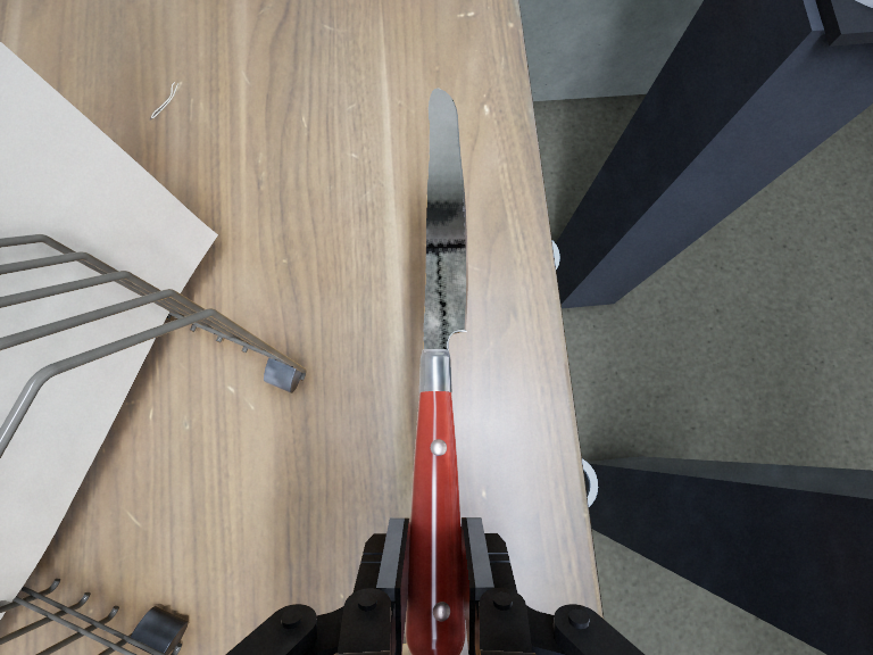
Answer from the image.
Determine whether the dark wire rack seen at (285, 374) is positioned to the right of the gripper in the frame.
No
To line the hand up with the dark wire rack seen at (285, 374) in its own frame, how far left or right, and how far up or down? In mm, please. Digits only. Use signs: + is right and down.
[-95, -13]
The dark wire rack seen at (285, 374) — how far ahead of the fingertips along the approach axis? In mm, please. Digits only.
162
